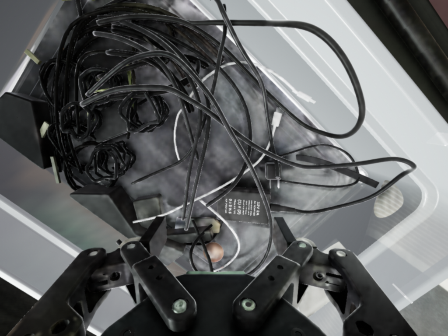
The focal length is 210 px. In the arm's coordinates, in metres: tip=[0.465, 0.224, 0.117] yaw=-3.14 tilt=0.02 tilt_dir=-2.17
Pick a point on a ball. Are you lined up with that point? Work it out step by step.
Ball: at (214, 252)
Spot straight below the gripper: (220, 172)
Offset right in the image ≈ -0.009 m
Offset up in the image ≈ -0.118 m
Image right, in the arm's axes = (cos(yaw), sin(yaw)) = (cos(-3.14), sin(-3.14)) = (-1.000, -0.002)
Image up, in the arm's axes = (-sin(yaw), cos(yaw)) = (0.002, -1.000)
Move = offset right · image right + offset up · image up = -0.009 · (-1.000, -0.002) + (-0.118) · (0.002, -1.000) = (0.009, 0.118) m
Goal = tip + move = (0.465, 0.224) + (0.009, 0.118) = (0.474, 0.342) m
Distance to move = √(0.009² + 0.118²) = 0.118 m
Lined up (within 0.02 m)? 0.118 ≥ 0.02, so no
